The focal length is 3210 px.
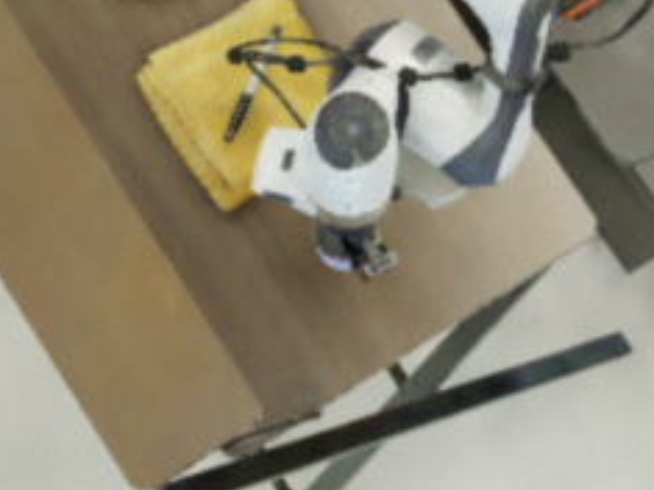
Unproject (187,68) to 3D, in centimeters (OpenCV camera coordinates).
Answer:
(-14.3, -18.1, 331.4)

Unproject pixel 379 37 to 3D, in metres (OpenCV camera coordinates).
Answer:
(0.048, -0.189, 2.936)

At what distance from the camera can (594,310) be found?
3975 millimetres

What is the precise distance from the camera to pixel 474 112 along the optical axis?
2906mm

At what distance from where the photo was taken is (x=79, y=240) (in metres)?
3.164

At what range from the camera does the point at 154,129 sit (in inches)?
130.67

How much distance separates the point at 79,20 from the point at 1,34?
153 mm

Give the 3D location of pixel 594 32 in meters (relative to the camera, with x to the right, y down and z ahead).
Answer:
(0.271, -0.216, 3.254)

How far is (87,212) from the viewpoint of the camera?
3.169 m

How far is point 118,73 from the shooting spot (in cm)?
333.4

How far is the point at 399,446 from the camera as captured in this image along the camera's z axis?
12.952 feet

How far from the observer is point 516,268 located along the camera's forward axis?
128.79 inches

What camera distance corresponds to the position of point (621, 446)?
3.934 meters
